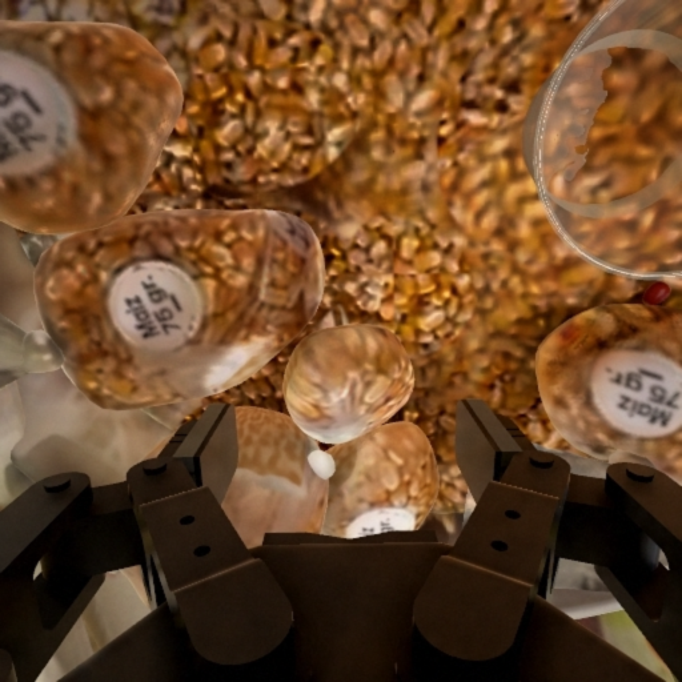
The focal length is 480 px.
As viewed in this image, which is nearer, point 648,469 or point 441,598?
point 441,598

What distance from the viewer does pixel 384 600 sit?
0.071 metres

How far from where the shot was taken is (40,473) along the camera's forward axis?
195mm

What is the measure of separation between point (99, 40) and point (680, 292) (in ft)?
0.698

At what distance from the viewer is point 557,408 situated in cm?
18.5

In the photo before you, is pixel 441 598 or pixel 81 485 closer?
pixel 441 598

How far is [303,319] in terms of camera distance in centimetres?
18.8

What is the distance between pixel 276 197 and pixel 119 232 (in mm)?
70

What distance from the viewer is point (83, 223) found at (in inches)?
5.19

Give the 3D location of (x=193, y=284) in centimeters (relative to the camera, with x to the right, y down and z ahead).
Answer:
(-5.0, -1.9, 16.5)

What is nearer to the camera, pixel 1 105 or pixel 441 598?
pixel 441 598

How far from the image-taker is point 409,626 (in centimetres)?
6.7

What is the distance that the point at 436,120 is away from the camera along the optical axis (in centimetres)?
19.0

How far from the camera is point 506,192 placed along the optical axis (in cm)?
19.0

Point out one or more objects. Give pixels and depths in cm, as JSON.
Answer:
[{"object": "filled kernel bag", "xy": [358, 381], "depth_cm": 18.5}, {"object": "clear plastic cup", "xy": [636, 228], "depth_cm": 16.3}]

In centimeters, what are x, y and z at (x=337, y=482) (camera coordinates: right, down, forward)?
(-0.1, 6.1, 21.0)

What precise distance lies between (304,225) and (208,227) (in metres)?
0.039

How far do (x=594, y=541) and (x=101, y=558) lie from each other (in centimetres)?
10.4
